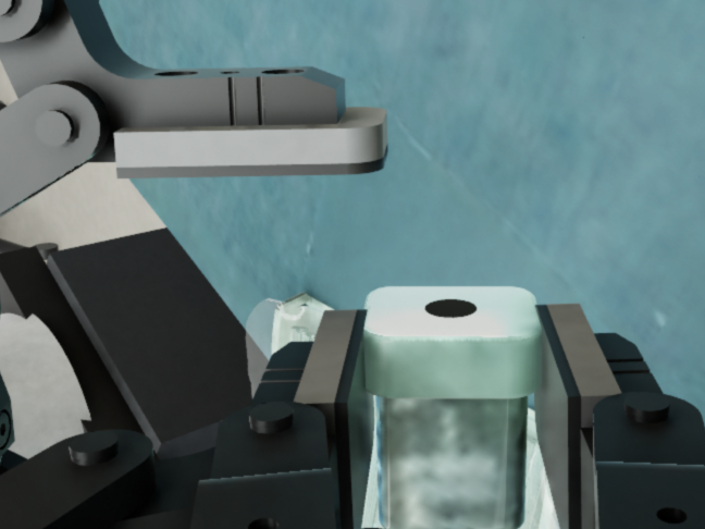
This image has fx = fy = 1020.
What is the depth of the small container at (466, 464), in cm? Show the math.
True span ~ 2.2 cm
Opposite edges: (377, 464), (526, 464)
Span in the image = 526 - 377 = 149 px
Distance = focal length * true span / span in the image = 1020 * 2.2 / 149 = 15.1 cm
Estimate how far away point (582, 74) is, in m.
0.300
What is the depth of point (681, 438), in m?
0.109
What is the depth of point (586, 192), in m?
0.305
